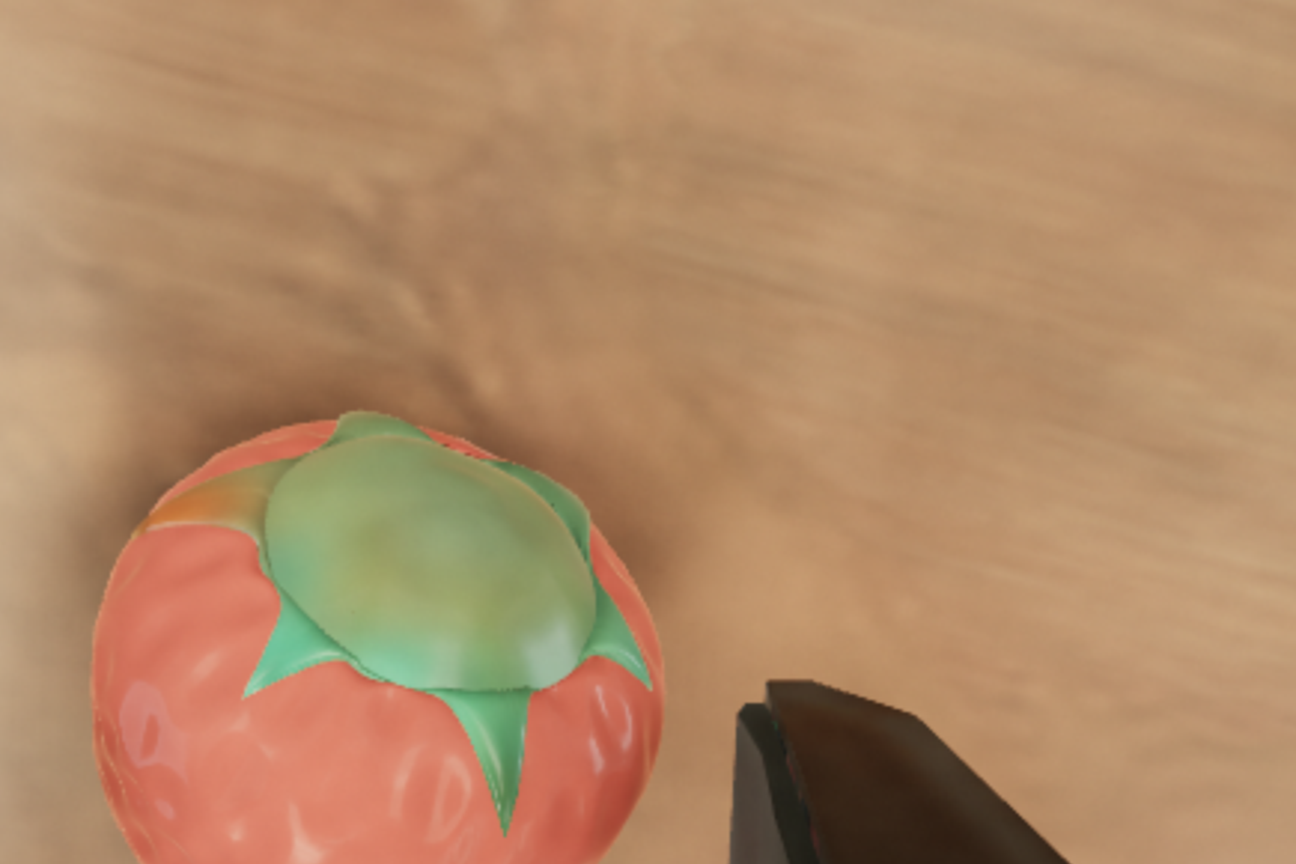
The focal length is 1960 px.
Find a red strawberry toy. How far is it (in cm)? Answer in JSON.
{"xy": [409, 594], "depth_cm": 12.2}
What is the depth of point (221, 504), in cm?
12.8
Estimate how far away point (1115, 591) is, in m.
0.158
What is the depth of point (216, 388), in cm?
15.1
